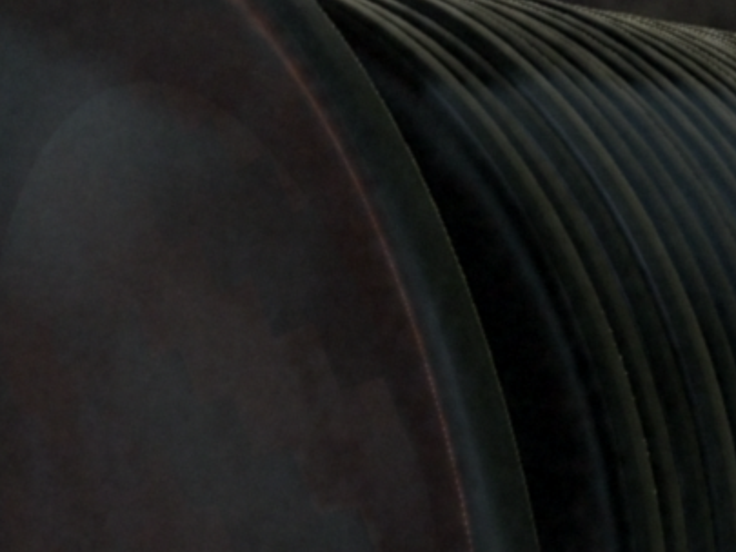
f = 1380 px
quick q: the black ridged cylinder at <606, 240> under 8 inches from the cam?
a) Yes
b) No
b
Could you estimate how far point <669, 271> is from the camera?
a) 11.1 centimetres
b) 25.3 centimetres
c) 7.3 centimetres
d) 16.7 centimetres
b
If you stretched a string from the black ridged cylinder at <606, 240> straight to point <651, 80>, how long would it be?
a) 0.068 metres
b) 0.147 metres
a
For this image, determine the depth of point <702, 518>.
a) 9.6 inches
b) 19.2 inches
a
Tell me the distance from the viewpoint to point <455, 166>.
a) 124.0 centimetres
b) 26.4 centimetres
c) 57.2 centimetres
b
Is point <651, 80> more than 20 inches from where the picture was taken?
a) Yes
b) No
b
